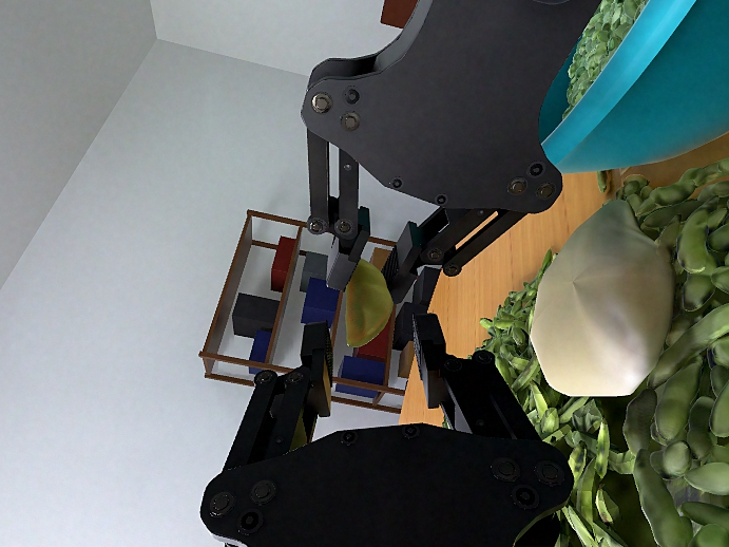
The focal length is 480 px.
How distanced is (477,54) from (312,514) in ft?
0.420

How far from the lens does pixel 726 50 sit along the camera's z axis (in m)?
0.225

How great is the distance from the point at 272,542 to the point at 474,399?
2.61 inches

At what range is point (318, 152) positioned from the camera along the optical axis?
6.12 inches

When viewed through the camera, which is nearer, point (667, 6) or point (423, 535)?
point (423, 535)

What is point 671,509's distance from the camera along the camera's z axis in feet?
0.602

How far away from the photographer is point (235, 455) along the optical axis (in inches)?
5.09

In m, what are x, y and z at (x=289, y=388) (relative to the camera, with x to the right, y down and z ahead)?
(-0.023, 0.036, 0.148)

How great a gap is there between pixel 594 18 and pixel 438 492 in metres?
0.486

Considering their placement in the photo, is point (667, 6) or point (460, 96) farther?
point (667, 6)

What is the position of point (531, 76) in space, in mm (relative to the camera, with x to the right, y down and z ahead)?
(48, -57, 140)

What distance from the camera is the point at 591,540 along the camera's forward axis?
0.256 m

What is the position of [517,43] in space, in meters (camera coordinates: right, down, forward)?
(0.043, -0.064, 0.135)

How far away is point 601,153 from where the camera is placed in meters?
0.296

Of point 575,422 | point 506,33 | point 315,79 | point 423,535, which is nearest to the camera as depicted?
point 423,535

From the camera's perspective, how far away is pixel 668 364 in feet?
0.757

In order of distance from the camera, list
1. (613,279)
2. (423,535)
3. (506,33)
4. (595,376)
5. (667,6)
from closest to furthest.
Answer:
1. (423,535)
2. (506,33)
3. (667,6)
4. (595,376)
5. (613,279)

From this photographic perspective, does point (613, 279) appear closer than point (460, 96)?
No

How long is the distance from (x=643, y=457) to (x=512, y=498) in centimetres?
13.4

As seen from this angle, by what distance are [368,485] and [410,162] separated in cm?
9.7

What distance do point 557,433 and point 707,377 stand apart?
4.32 inches

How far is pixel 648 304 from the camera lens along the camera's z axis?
9.49 inches

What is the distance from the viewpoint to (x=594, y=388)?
24.8 cm
